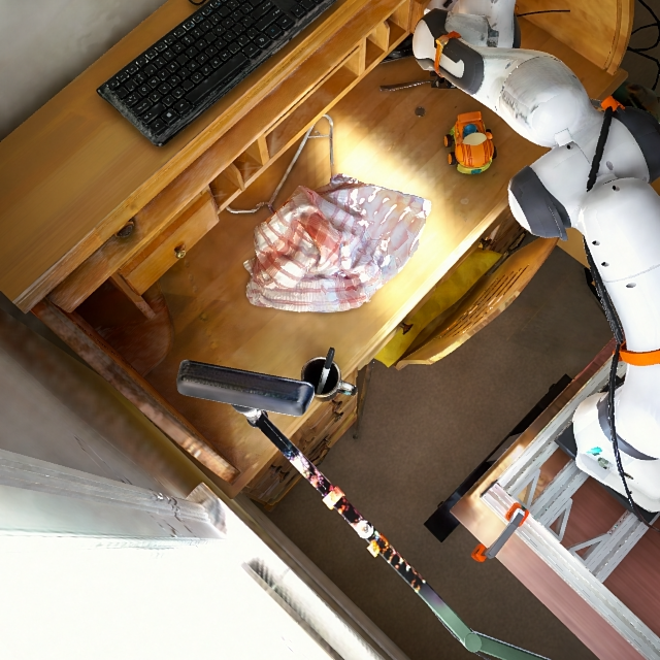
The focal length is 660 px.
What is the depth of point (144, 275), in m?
1.151
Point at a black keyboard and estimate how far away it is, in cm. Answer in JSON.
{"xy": [216, 57], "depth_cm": 99.7}
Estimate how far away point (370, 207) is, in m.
1.376
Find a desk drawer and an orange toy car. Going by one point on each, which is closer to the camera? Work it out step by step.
Desk drawer: at (153, 254), depth ≈ 112.7 cm
Orange toy car: at (474, 155), depth ≈ 137.6 cm
Comparison: 112.7 < 137.6
Closer: desk drawer
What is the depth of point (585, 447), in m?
1.163
